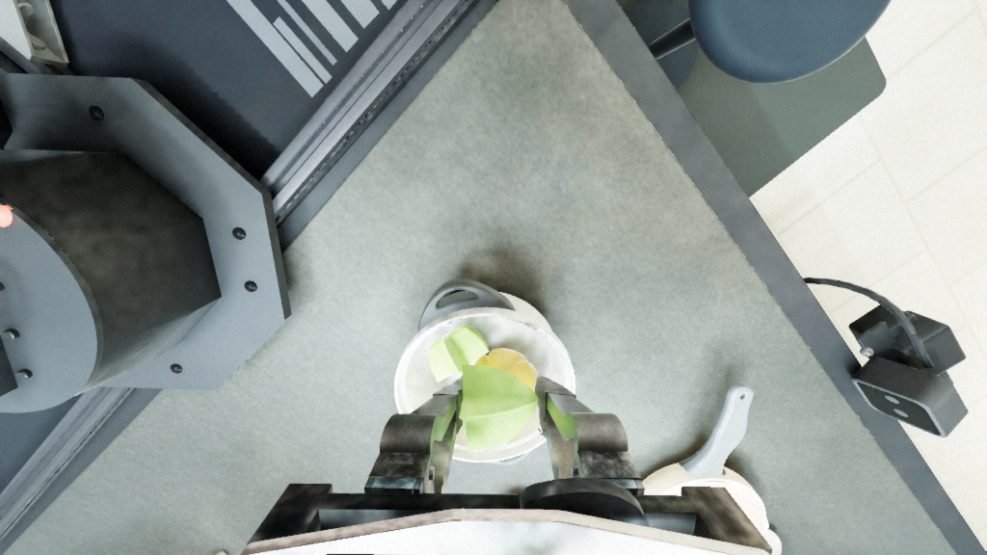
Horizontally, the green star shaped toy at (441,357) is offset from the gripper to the left.
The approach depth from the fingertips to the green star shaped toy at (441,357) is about 0.043 metres.
